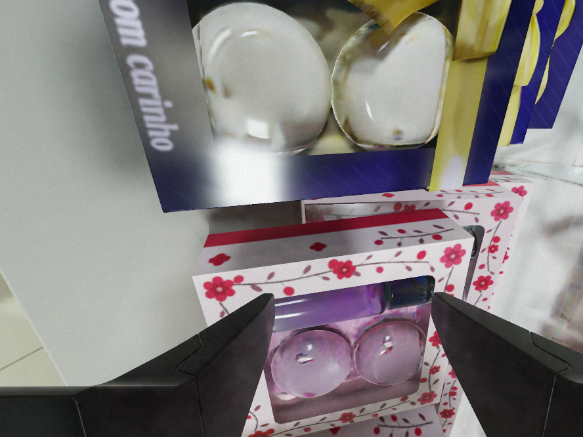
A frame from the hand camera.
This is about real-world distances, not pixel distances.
[request] Estimate the distance that separates the point at (250, 404) and the point at (352, 246).
[reply] ~3.9 inches
[request] Of the point at (352, 246) and the point at (456, 313), which lies nearer to the camera?
[reply] The point at (456, 313) is closest.
[request] Estimate the camera's range to the point at (174, 406).
[reply] Around 2.0 inches.
[request] how far away is the point at (451, 344) from the camera in this shot
[reply] Looks like 3.2 inches.
[request] In the actual world, the point at (252, 319) is how far from the point at (451, 344)?
[reply] Best guess: 2.5 inches.
[request] If I'm looking through this camera, how far away is the point at (230, 431)?
[reply] Somewhere near 2.8 inches.
[request] So how far away from us is the point at (250, 404) in this picture?
[reply] It's 3.2 inches away.
